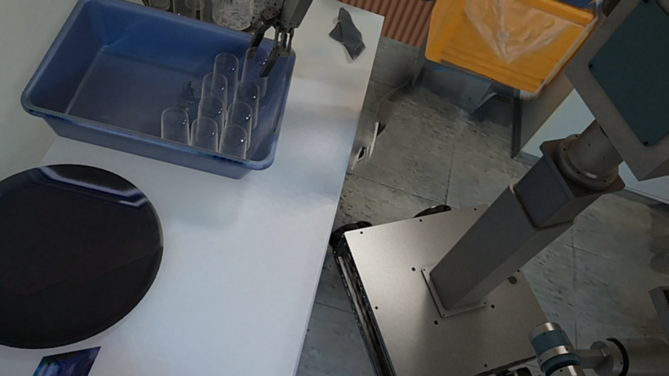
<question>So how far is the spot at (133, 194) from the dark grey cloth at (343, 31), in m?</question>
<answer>0.76m</answer>
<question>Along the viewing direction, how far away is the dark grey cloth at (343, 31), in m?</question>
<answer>1.56m</answer>
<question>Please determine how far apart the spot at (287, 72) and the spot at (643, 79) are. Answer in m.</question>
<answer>0.72m</answer>
